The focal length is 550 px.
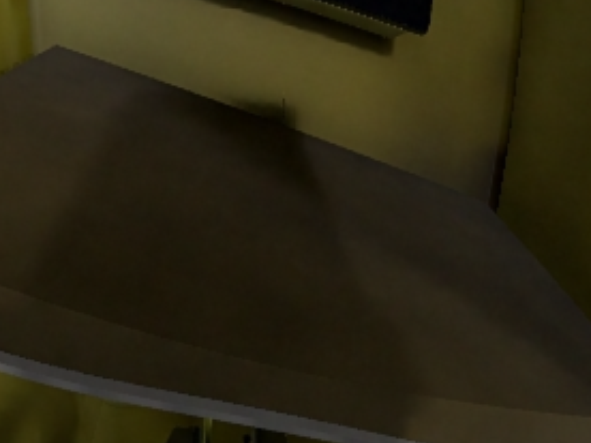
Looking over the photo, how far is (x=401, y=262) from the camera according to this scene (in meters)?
0.080

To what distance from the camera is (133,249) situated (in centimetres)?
5.5

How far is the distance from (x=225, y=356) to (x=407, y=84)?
92 mm

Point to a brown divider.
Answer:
(240, 236)

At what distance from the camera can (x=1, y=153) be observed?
0.193 feet

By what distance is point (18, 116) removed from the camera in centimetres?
6.9

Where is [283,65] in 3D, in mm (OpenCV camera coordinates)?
(-2, -34, 117)

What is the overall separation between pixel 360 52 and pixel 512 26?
0.124 feet

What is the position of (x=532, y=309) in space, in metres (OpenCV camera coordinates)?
(0.039, 0.015, 0.084)

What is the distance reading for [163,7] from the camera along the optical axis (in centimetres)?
10.8

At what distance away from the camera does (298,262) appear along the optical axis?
0.067 metres

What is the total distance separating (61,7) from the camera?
0.105m

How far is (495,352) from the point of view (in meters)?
0.067

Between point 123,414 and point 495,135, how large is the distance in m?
0.131

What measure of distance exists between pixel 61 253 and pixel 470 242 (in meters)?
0.076
